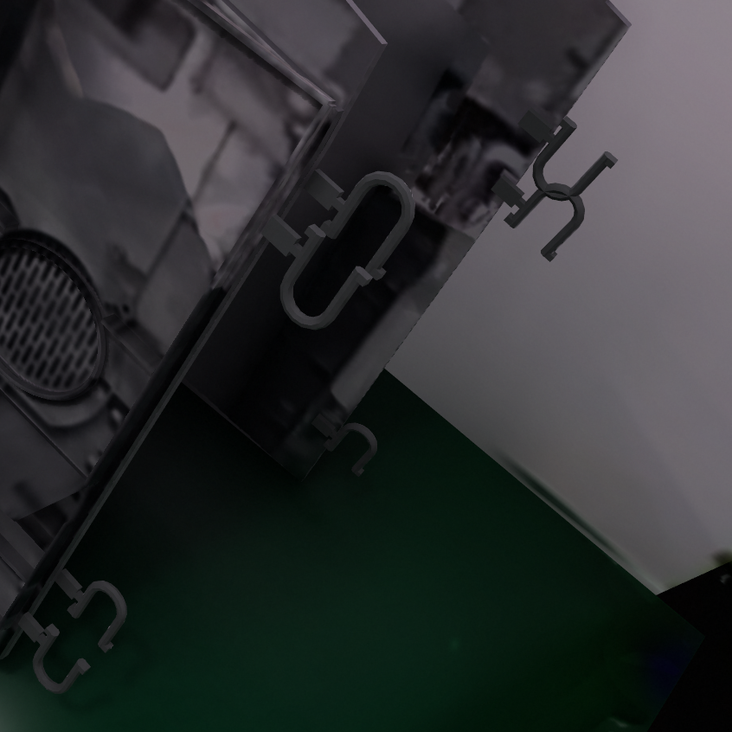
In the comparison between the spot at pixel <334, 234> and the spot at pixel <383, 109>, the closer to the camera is the spot at pixel <334, 234>.
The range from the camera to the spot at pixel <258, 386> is 584 mm.
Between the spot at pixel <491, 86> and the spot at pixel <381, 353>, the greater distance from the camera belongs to the spot at pixel <381, 353>.
